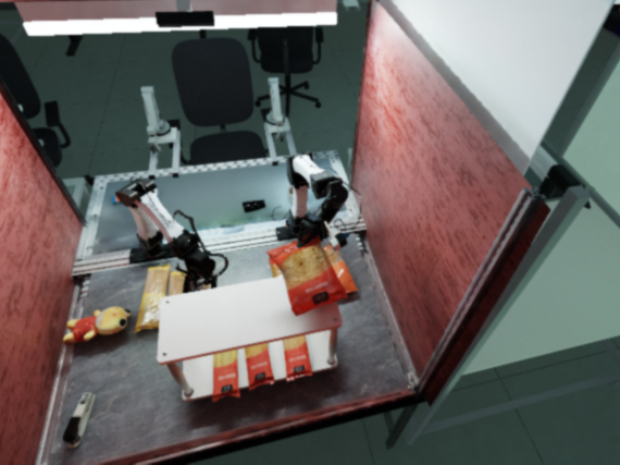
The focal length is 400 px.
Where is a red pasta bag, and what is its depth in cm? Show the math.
Pixel: (307, 265)
Edge pixels: (293, 241), (320, 305)
Span in pixels = √((320 - 293)² + (305 - 241)²) = 69 px
Real span ≈ 20.9 cm
Distance from the camera = focal length · real span / span in pixels = 400 · 20.9 / 69 = 121.2 cm
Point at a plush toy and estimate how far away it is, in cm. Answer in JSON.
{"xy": [90, 329], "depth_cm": 137.3}
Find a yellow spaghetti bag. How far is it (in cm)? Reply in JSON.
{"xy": [160, 281], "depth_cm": 156.9}
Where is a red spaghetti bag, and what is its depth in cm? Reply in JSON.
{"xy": [257, 356], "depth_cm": 131.1}
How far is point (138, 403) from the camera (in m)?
1.278
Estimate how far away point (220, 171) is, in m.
2.060
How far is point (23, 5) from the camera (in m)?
1.136
